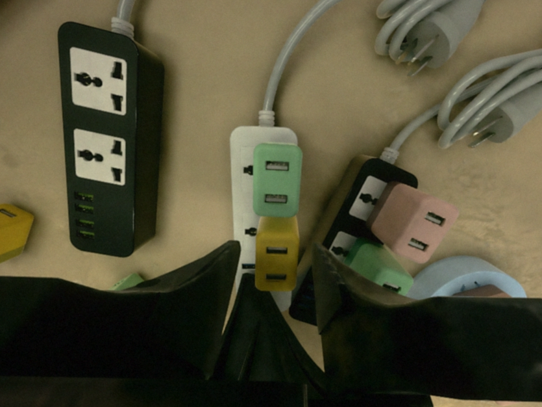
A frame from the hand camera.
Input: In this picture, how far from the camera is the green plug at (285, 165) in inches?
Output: 4.6 inches.
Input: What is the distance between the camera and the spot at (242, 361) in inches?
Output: 6.1 inches.
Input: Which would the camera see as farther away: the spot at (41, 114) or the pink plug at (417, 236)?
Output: The spot at (41, 114).
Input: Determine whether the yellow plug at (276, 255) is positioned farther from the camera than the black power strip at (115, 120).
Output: No.
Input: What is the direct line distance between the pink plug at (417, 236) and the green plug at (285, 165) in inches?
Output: 3.5 inches.
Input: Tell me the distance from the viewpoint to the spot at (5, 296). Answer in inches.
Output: 1.4 inches.
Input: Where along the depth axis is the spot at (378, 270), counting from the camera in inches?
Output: 5.0 inches.
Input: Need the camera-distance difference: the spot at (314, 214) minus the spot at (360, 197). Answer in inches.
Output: 1.0 inches.
